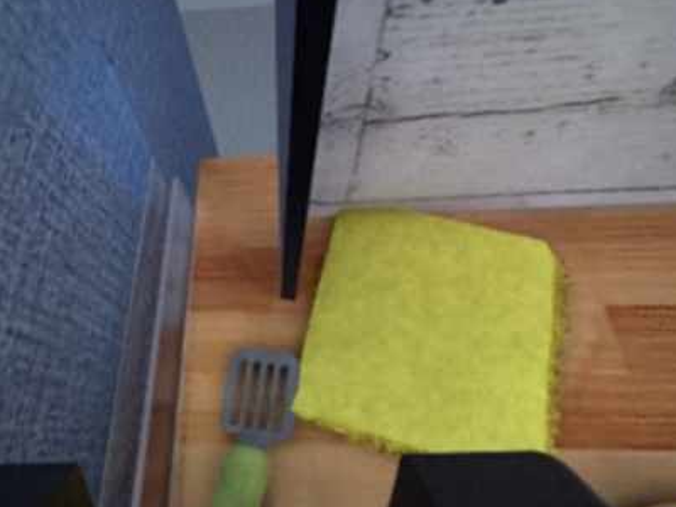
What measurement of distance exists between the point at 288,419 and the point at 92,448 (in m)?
0.080

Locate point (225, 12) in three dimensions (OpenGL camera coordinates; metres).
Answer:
(-0.484, 0.966, -1.678)

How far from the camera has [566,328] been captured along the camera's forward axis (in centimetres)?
19.6

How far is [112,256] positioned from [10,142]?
0.070 meters

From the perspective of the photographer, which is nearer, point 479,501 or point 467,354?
point 479,501

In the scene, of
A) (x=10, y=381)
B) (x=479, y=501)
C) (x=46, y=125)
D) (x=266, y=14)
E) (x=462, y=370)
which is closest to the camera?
(x=479, y=501)

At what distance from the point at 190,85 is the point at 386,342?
0.261 m

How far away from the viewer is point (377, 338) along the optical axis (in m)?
0.180

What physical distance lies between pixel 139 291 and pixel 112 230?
41mm

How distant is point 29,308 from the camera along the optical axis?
0.108 meters

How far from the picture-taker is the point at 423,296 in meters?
0.191

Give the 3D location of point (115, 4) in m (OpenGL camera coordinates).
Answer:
(-0.107, 0.116, -0.185)

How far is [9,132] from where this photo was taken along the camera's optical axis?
0.105 m

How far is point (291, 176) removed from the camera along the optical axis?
4.27 inches

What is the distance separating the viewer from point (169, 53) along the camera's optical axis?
267mm

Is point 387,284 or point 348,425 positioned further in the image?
point 387,284

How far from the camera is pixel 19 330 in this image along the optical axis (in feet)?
0.338
